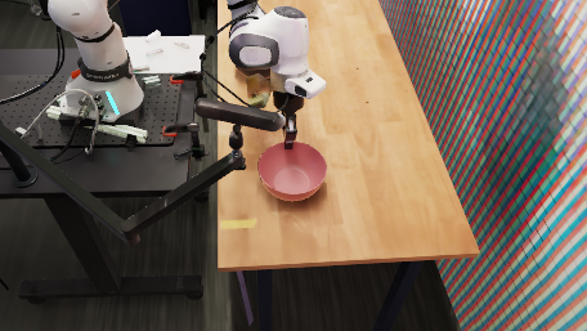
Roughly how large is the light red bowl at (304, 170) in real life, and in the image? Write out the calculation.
Physical span ≈ 16.8 cm
Edges: (259, 171), (326, 171)
Apparent span = 326 − 259 = 67 px
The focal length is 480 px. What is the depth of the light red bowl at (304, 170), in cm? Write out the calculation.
Depth = focal length × physical span / apparent span = 480 × 16.8 / 67 = 120.4 cm
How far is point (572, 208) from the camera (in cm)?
114.1
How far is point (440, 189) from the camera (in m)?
1.226
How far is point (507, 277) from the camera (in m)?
1.429
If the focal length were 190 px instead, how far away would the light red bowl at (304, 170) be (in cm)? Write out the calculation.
Depth = focal length × physical span / apparent span = 190 × 16.8 / 67 = 47.6 cm
